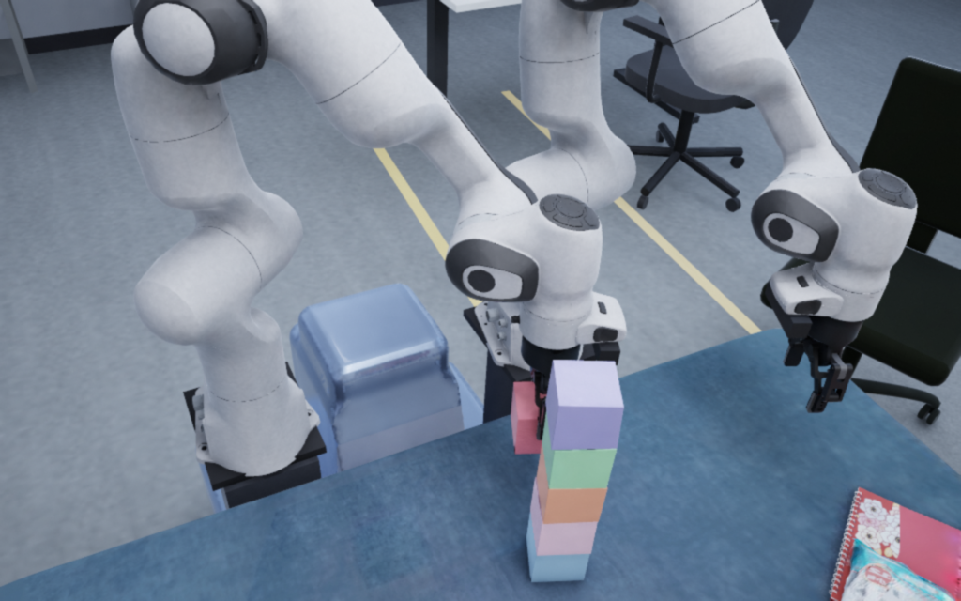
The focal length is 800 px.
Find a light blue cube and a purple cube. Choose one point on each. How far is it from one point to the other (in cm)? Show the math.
Light blue cube: at (550, 567), depth ≈ 103.7 cm
Purple cube: at (575, 402), depth ≈ 84.3 cm
Gap across the image ≈ 24.0 cm
Depth gap = 103.7 - 84.3 = 19.4 cm
Distance = sqrt(gap across the image^2 + depth gap^2) = sqrt(24.0^2 + 19.4^2) = 30.9 cm
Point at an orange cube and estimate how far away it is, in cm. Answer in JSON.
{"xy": [586, 498], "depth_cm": 93.9}
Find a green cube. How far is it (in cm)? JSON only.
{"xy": [583, 464], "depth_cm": 89.9}
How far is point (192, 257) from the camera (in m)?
0.93
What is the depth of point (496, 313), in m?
1.38
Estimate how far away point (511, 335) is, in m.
1.33
